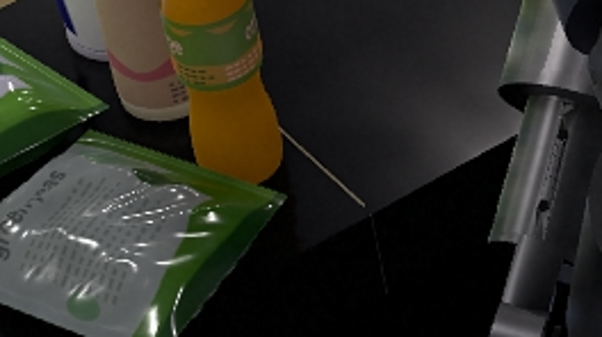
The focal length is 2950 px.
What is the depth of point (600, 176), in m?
0.974
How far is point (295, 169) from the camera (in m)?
1.600
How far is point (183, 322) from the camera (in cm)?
148.3
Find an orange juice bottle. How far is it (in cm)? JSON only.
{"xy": [224, 44], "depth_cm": 153.6}
